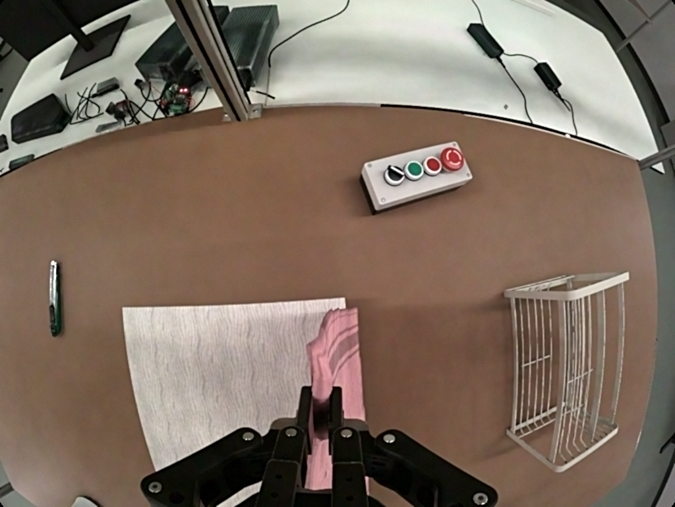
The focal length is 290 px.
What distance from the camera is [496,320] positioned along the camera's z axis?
1.551ft

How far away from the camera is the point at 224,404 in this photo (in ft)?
1.198

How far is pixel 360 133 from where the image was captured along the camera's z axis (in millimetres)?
500

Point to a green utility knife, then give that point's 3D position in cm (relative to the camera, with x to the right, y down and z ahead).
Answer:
[56, 317], at (-61.9, 14.1, 40.9)

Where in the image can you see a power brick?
[492,49]

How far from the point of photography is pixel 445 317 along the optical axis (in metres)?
0.469

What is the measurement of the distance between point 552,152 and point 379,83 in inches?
17.23

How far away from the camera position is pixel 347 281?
0.469 meters

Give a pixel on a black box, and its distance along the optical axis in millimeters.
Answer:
(47, 108), 449 millimeters

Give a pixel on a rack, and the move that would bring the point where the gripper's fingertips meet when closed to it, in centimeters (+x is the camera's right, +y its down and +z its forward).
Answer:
[567, 296], offset (33.0, -2.7, 15.6)

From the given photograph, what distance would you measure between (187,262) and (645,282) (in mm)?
1186

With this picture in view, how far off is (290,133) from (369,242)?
245mm

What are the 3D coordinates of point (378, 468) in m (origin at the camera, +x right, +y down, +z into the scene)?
(0.017, 0.092, 0.099)

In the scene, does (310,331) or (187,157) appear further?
(187,157)

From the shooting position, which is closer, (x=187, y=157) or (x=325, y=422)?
(x=325, y=422)

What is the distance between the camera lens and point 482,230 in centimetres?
49.1

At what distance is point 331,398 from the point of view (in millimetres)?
139

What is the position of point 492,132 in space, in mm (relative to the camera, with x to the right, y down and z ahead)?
(332, -258, 519)

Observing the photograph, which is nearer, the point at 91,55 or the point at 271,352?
the point at 271,352

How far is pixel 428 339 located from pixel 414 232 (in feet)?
0.609

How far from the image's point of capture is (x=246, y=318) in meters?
0.382
